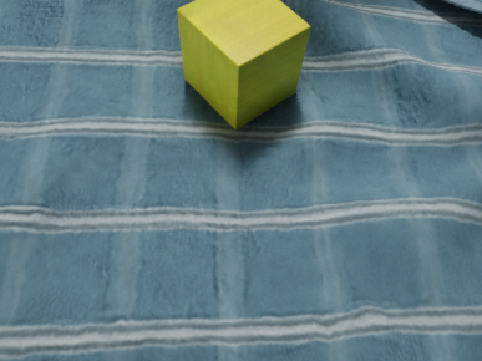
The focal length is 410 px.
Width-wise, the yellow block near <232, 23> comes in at 75 millimeters.
